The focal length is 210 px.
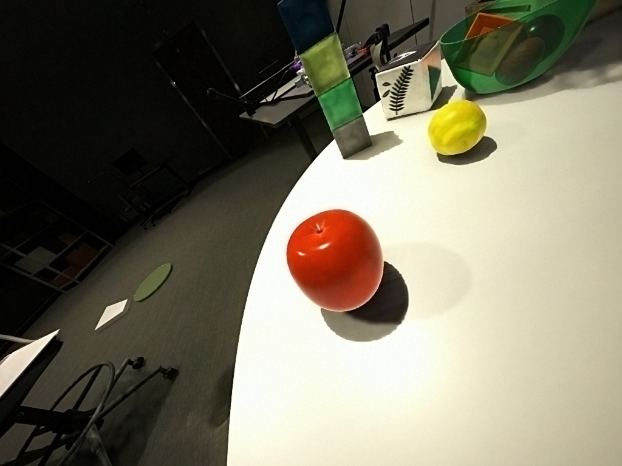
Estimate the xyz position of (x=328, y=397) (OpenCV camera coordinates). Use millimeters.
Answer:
(12, 112, 146)

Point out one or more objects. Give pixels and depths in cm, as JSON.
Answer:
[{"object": "red toy food", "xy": [347, 244], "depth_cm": 13.9}, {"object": "yellow lemon", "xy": [458, 116], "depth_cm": 21.8}, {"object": "grey cube", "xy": [347, 141], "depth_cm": 36.4}, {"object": "blue cube", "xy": [302, 30], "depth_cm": 27.3}, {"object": "light green cube", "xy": [327, 73], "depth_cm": 30.3}, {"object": "black white cube", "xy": [404, 91], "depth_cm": 35.5}]

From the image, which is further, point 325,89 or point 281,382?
point 325,89

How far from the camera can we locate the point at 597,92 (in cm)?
21.7

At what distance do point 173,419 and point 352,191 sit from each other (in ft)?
4.648

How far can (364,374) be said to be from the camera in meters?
0.146

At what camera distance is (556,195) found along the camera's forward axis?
0.166 metres

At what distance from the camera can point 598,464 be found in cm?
8.7

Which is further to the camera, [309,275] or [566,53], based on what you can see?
[566,53]

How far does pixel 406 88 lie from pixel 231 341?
1.350 meters

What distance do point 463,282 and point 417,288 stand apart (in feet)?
0.100

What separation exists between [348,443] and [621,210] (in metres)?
0.229

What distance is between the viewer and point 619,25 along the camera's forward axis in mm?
274

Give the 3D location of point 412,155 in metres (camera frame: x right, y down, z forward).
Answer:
(0.139, -0.107, 0.294)

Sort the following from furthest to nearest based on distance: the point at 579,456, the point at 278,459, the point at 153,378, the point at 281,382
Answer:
the point at 153,378 > the point at 281,382 > the point at 278,459 > the point at 579,456

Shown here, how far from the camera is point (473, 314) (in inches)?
5.50

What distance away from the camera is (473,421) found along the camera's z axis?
10.9 cm

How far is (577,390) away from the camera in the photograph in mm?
101
